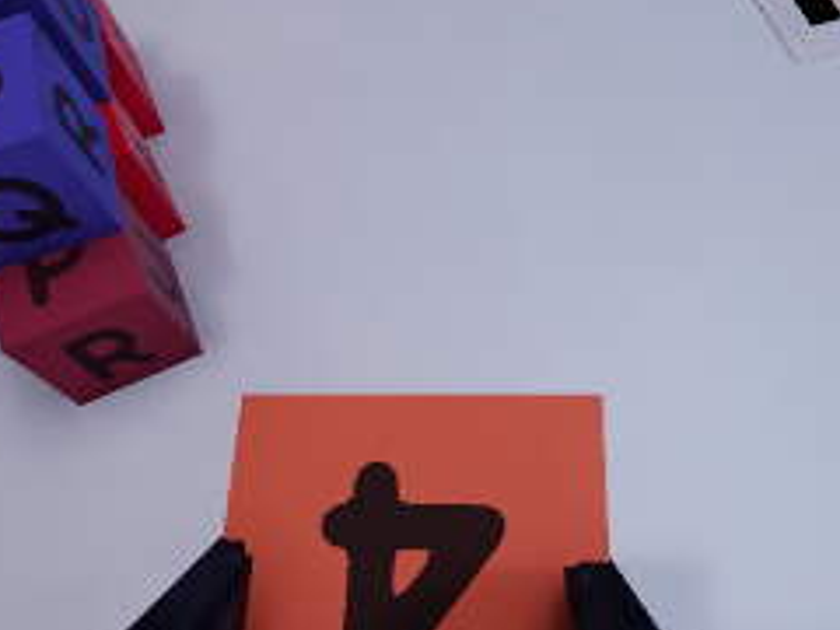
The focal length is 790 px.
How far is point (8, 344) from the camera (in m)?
0.25
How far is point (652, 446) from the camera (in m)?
0.27
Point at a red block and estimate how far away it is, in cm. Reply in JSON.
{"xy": [127, 295], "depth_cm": 25.4}
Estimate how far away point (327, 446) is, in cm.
10.5
